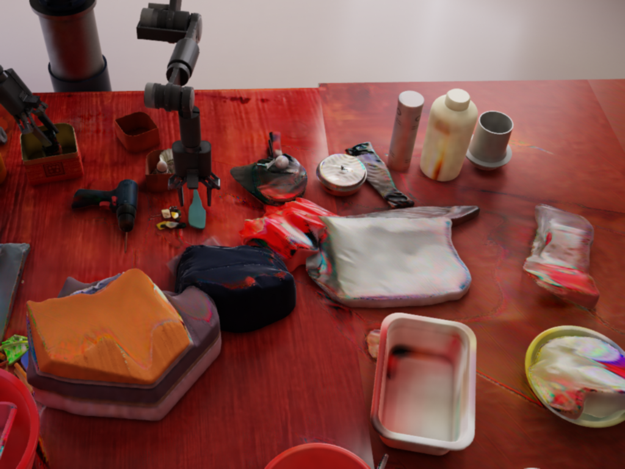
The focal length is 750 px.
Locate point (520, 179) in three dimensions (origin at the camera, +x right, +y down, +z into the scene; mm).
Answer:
(599, -159, 2153)

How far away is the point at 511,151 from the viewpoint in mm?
2158

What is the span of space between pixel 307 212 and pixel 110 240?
0.51 metres

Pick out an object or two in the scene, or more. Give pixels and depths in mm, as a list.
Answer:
- orange-brown container [132,130]: 2186 mm
- navy bundled cloth [246,279]: 1673 mm
- red plastic bag [289,226]: 1902 mm
- folded orange cloth [99,338]: 1502 mm
- rectangular plastic container [417,372]: 1719 mm

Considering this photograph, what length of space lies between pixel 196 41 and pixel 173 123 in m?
0.41

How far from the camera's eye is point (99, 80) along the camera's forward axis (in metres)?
2.33

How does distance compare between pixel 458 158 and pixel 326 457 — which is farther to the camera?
pixel 458 158

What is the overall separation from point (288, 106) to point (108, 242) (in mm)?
719

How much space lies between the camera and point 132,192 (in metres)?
1.97

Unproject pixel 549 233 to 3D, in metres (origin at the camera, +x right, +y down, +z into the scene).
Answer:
(0.619, -0.002, 1.962)

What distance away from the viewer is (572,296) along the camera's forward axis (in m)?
1.84

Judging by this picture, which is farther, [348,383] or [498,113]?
[498,113]

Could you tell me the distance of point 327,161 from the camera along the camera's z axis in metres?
2.09

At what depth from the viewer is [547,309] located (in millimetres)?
1860

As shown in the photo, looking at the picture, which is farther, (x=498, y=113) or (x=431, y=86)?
(x=431, y=86)

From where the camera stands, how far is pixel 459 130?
1972 mm

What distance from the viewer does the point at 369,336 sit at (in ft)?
5.81

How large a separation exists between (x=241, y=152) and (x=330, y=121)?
0.991 feet
